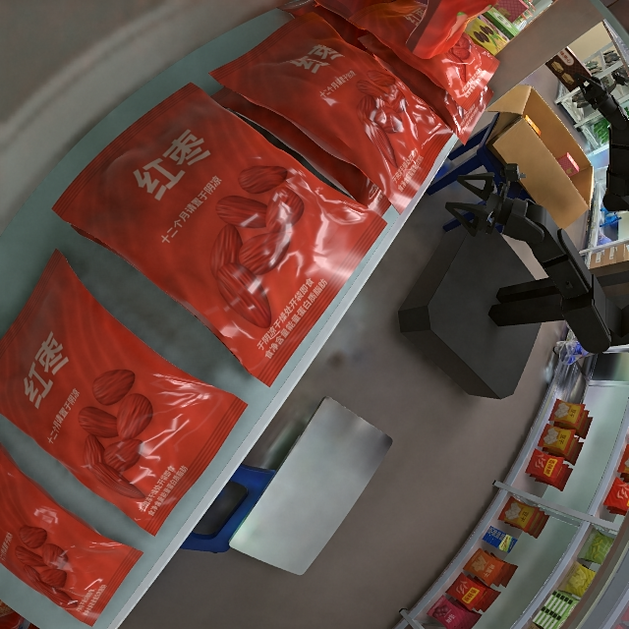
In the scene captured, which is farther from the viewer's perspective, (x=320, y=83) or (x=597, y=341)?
(x=597, y=341)

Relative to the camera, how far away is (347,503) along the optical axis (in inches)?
41.16

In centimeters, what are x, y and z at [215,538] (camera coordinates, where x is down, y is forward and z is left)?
(79.2, 92.3, 35.0)

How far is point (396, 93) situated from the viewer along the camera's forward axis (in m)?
0.228

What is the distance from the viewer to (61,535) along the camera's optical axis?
0.507ft

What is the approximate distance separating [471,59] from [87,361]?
0.422m

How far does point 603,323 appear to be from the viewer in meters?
0.497

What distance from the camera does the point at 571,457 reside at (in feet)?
4.060

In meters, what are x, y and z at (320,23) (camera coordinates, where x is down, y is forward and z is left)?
(-0.275, 0.219, -0.006)

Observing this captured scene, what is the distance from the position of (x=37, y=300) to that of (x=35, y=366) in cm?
5.4

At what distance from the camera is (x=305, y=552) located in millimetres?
981

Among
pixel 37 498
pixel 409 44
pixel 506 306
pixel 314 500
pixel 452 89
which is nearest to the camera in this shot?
pixel 37 498

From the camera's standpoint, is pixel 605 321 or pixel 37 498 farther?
pixel 605 321

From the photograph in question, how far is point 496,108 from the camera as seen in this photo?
2.965 feet

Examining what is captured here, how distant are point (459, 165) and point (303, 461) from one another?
134.0 centimetres

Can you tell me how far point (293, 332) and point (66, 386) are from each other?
0.162 m

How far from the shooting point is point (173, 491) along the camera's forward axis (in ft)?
0.668
